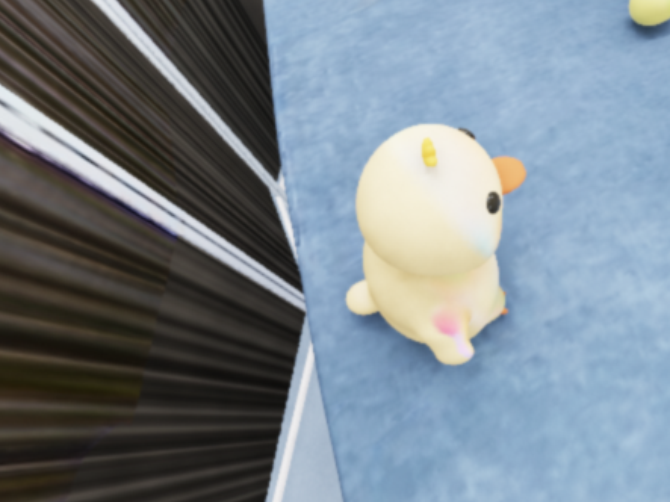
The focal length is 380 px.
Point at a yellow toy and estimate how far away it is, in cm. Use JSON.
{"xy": [413, 283], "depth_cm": 25.8}
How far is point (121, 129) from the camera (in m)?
0.585
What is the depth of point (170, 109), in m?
0.811
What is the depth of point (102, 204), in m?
0.489
